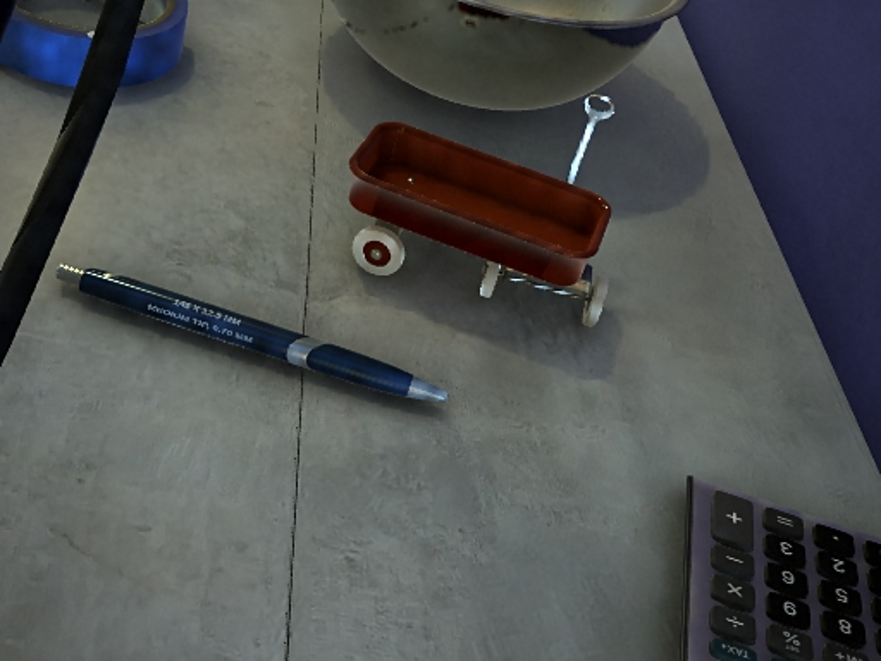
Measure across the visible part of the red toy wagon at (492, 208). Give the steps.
True span ≈ 10.2 cm
Endpoints: (353, 206), (610, 211)
Apparent span = √((610 - 353)² + (211 - 206)²) = 257 px
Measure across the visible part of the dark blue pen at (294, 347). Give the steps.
True span ≈ 14.4 cm
Endpoints: (57, 269), (447, 398)
Apparent span = √((447 - 57)² + (398 - 269)²) = 411 px
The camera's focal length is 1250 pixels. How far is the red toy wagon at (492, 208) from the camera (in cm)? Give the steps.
Depth = focal length × true span / apparent span = 1250 × 10.2 / 257 = 49.6 cm
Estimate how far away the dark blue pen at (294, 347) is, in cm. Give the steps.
Depth = focal length × true span / apparent span = 1250 × 14.4 / 411 = 43.8 cm
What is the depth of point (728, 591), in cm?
38.5
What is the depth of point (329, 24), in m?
0.659
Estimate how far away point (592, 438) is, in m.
0.452
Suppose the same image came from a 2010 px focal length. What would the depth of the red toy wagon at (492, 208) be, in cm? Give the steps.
Depth = focal length × true span / apparent span = 2010 × 10.2 / 257 = 79.8 cm
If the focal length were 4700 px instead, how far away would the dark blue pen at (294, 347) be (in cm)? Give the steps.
Depth = focal length × true span / apparent span = 4700 × 14.4 / 411 = 164.7 cm
